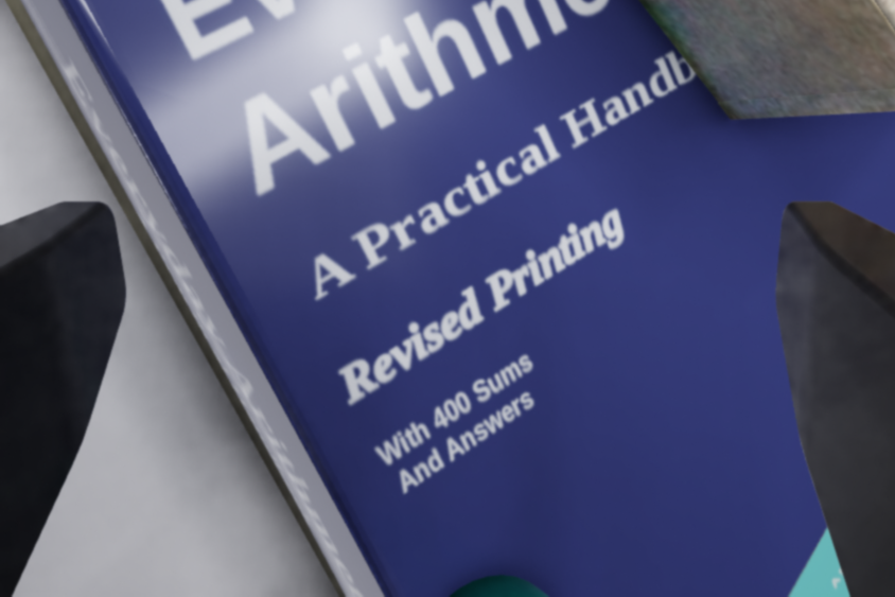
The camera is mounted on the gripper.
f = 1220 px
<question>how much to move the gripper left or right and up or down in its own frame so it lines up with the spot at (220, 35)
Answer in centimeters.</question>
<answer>left by 4.5, down by 1.0</answer>
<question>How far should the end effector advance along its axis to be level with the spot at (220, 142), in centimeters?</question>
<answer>8.9</answer>
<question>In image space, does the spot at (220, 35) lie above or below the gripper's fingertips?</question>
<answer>above</answer>
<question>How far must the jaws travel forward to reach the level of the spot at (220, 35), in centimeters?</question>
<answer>9.6</answer>
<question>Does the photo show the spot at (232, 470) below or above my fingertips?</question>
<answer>below</answer>
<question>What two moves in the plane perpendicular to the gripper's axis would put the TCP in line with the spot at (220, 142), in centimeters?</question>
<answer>left by 4.5, down by 2.6</answer>
